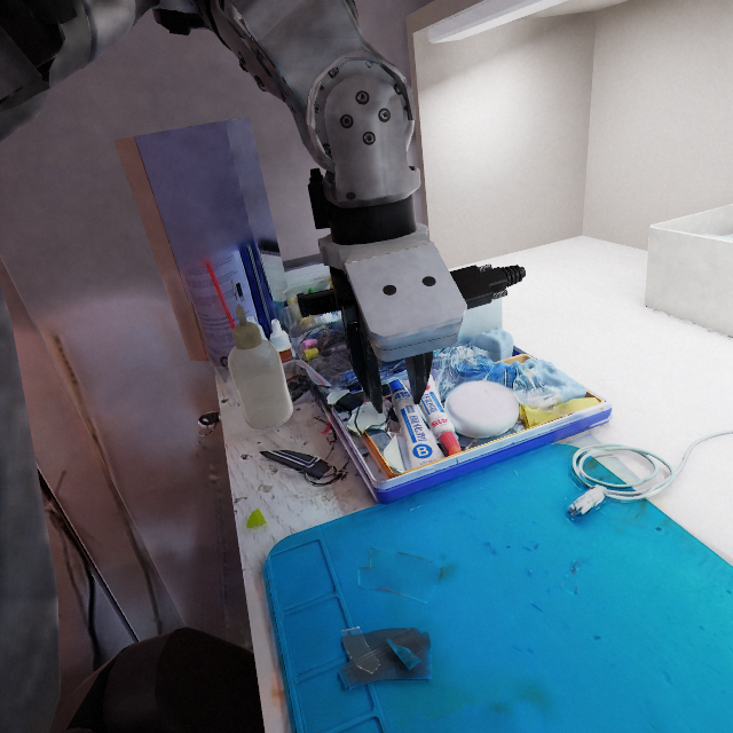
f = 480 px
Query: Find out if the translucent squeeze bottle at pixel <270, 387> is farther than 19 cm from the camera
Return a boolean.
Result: true
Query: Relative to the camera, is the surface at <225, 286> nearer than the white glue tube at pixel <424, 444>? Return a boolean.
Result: false
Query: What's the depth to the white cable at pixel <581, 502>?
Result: 25.5 cm
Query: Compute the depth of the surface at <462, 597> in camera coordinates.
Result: 22.3 cm
